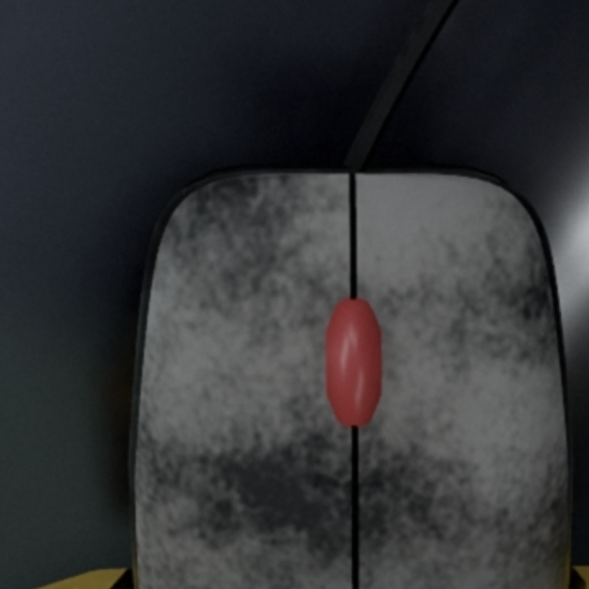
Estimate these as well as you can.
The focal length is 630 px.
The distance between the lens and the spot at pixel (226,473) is 0.067m.
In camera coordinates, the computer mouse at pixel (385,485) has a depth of 0.066m.
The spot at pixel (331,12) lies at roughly 0.086m from the camera.
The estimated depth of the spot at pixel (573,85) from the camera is 0.086m.
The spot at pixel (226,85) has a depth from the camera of 0.089m.
